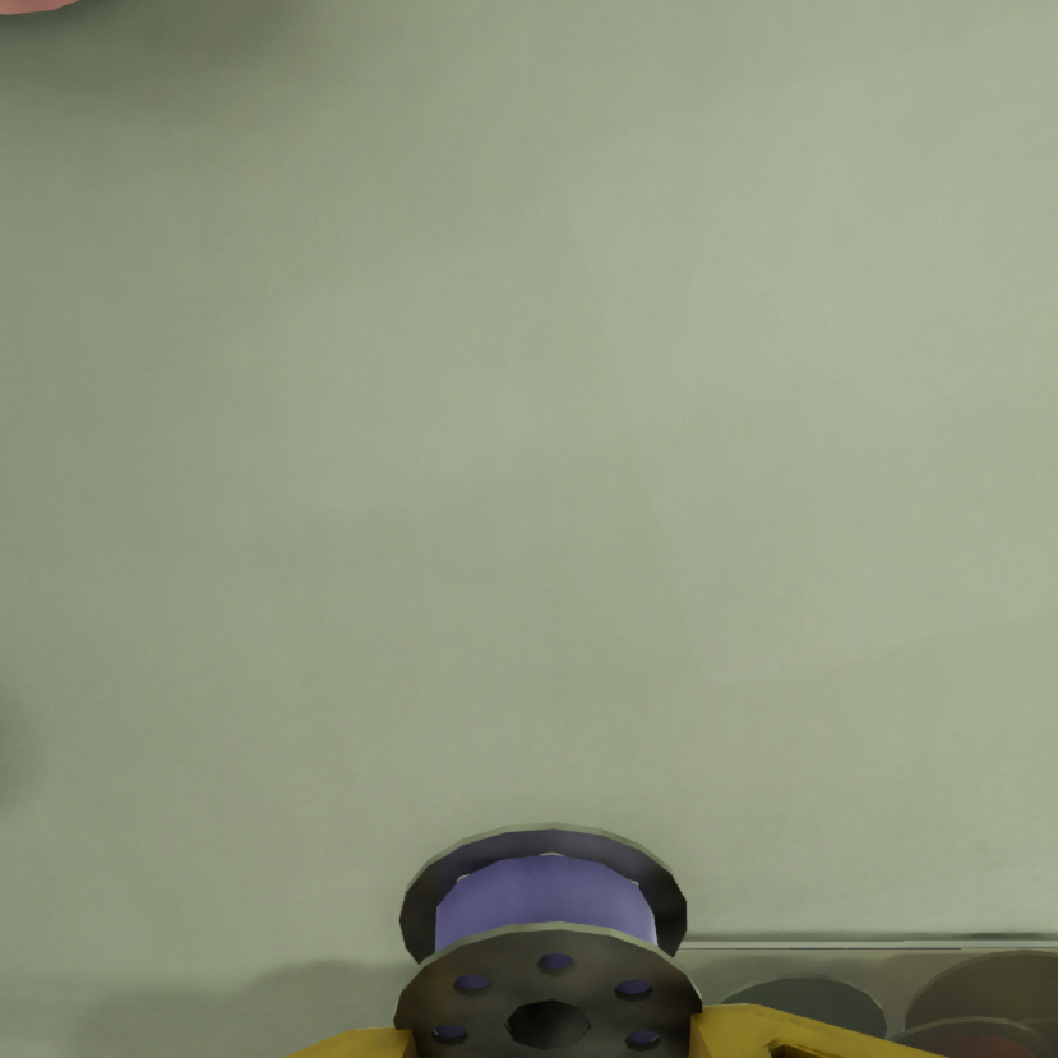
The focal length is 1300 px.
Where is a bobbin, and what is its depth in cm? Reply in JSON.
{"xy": [590, 989], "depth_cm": 8.6}
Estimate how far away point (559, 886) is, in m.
0.088
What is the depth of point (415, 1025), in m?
0.089
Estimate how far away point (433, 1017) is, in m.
0.088
